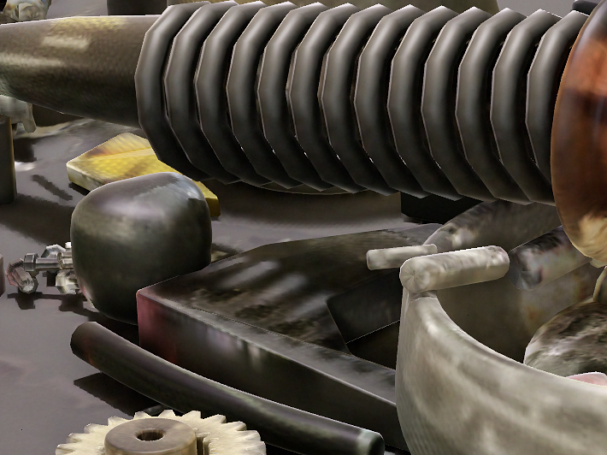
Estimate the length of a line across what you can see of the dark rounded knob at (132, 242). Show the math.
Actual span ≈ 2.7 cm
Edges: (79, 288), (198, 187)
Apparent span = √((198 - 79)² + (288 - 187)²) = 156 px
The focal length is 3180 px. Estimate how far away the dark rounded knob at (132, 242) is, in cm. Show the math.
Distance = focal length · actual span / apparent span = 3180 · 2.7 / 156 = 55.0 cm
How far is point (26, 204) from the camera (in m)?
0.61
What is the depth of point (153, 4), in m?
0.67
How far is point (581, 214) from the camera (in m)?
0.48
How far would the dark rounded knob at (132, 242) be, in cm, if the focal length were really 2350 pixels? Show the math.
Distance = focal length · actual span / apparent span = 2350 · 2.7 / 156 = 40.7 cm
